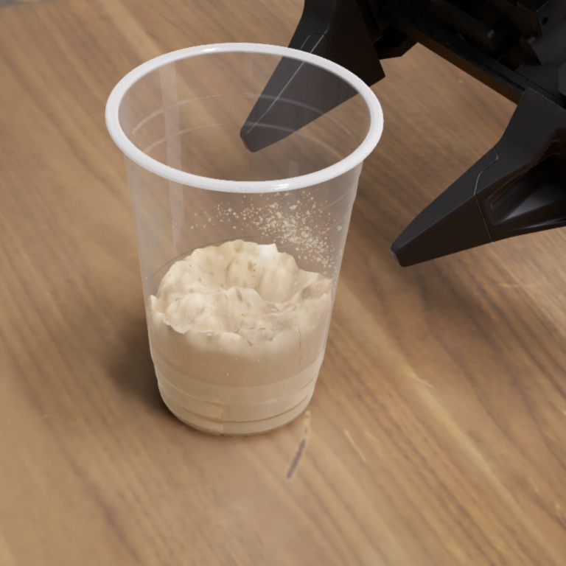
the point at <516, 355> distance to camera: 27.2 in
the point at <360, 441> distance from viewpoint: 25.5 in
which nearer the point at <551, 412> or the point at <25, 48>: the point at <551, 412>
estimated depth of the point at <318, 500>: 24.4 in
